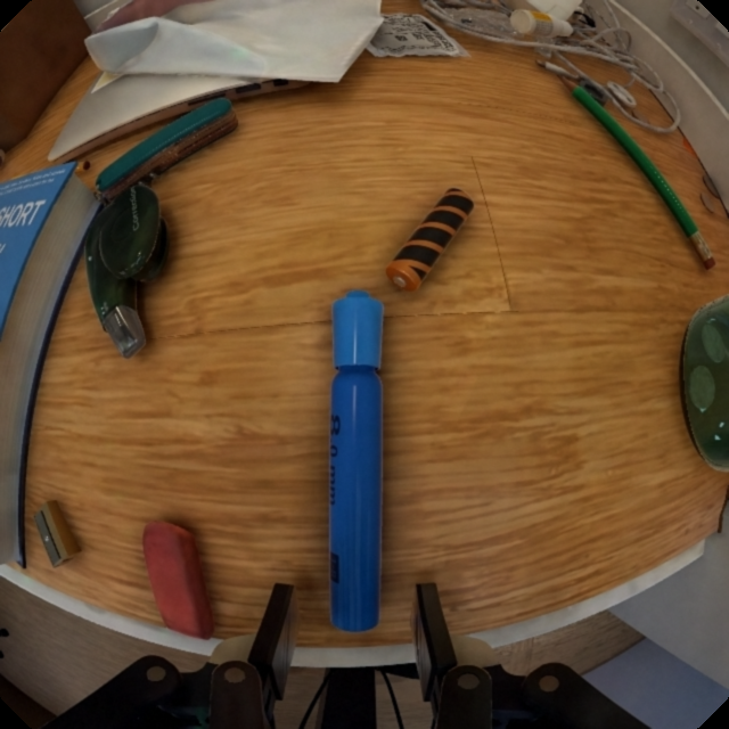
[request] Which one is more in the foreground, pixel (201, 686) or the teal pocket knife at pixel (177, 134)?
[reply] pixel (201, 686)
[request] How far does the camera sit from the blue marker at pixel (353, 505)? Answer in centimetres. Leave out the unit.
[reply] 10.0
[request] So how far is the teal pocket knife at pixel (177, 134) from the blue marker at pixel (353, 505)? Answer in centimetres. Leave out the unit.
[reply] 19.1
